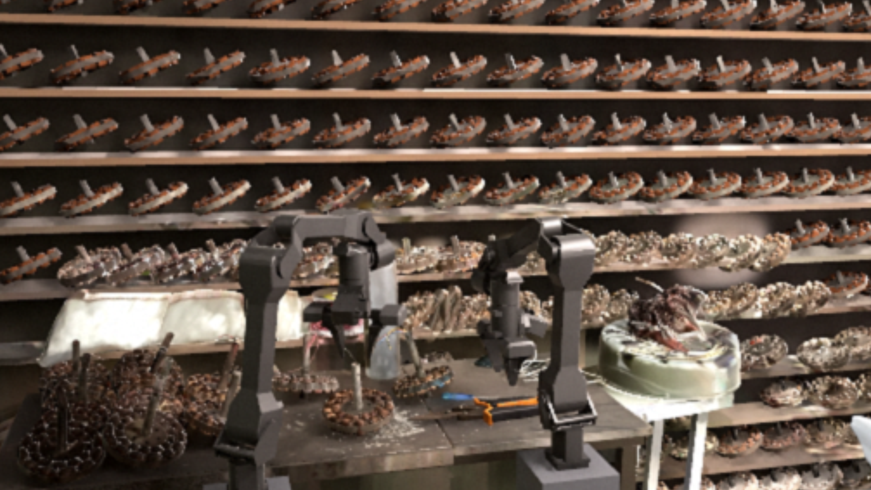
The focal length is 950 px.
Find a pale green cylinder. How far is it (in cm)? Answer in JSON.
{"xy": [636, 361], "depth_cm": 203.1}
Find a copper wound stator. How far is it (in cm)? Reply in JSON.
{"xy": [336, 414], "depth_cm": 178.3}
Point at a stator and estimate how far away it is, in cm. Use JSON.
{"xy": [154, 442], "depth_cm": 166.6}
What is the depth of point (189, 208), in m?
2.150
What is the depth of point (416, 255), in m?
2.223
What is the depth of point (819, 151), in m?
2.395
